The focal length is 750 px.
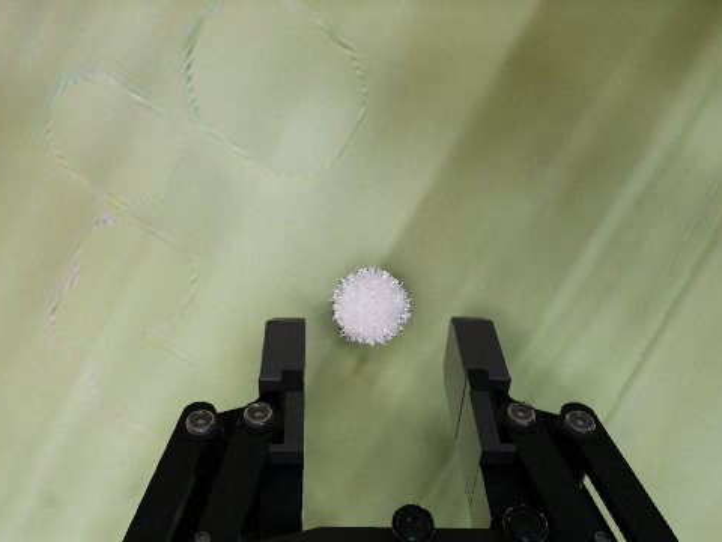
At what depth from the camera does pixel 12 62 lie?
173 mm

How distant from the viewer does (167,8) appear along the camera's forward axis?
173 mm

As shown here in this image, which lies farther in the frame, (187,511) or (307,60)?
(307,60)

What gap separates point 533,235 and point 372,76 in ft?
0.180

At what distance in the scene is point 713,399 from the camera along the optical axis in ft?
0.638

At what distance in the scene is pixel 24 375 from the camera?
184 mm

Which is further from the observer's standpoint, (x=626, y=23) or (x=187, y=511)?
(x=626, y=23)

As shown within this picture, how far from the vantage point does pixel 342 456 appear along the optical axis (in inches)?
7.55

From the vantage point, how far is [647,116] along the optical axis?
7.20 inches

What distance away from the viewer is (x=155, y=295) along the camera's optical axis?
18.3cm

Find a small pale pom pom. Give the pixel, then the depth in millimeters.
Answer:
(360,315), 171 millimeters

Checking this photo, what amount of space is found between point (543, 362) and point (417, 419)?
0.114 feet

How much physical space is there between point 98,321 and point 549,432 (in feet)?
0.364

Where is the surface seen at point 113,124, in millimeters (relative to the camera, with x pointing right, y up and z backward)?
(-59, 35, -176)

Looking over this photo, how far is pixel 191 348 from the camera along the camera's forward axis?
7.30 inches

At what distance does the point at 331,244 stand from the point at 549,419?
0.071 m

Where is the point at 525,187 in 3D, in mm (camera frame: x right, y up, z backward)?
(40, 20, -184)

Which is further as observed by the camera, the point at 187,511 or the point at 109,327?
the point at 109,327
